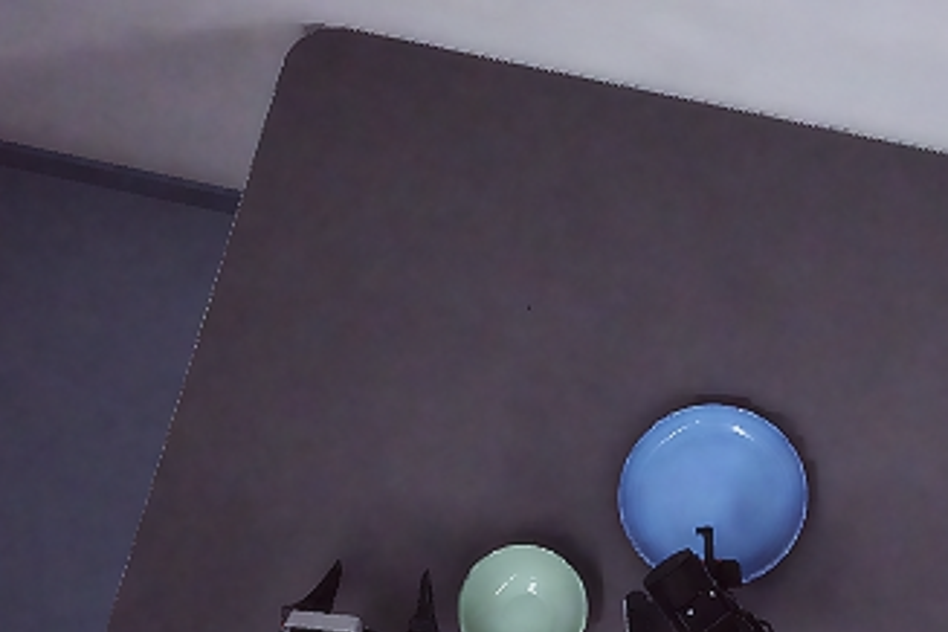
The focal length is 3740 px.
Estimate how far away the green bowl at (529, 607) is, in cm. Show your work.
Physical span ~ 13.5 cm
Opposite edges: (458, 608), (588, 608)
Apparent span = 588 - 458 = 130 px
Depth = focal length * physical span / apparent span = 3740 * 13.5 / 130 = 388.4 cm
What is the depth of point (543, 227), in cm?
399.1
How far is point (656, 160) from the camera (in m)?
4.01
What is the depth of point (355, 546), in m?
3.92
